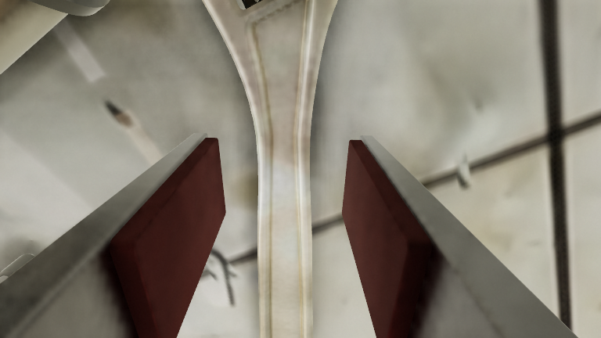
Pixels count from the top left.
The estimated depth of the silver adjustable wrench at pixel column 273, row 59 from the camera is 7 cm.
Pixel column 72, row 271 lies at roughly 3 cm from the camera.
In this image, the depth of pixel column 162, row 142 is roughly 9 cm.
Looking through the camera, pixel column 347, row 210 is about 7 cm away.
